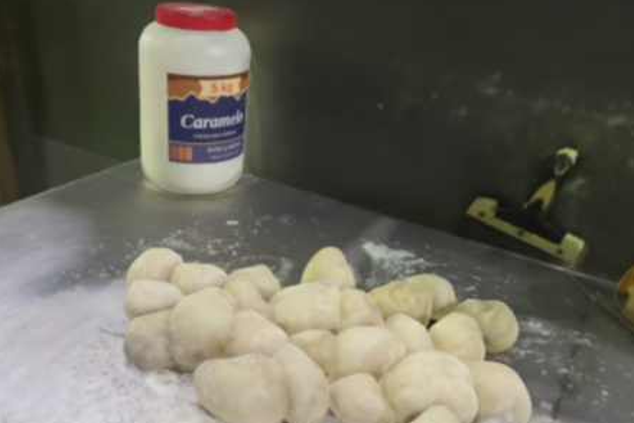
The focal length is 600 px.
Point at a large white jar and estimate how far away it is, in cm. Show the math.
Pixel: (178, 68)
Edge pixels: (184, 193), (196, 30)
Size in pixels = sqrt((196 - 184)^2 + (193 - 30)^2) = 163 px
Real size: about 22.7 cm
Distance from the camera = focal length * real size / size in pixels = 600 * 22.7 / 163 = 83.6 cm
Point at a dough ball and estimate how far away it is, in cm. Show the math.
Pixel: (373, 420)
Edge pixels: (339, 420), (382, 396)
Size in pixels = sqrt((382 - 339)^2 + (420 - 396)^2) = 49 px
Real size: about 4.1 cm
Distance from the camera = focal length * real size / size in pixels = 600 * 4.1 / 49 = 50.2 cm
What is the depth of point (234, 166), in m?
0.91
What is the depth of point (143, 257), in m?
0.65
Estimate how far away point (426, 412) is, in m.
0.47
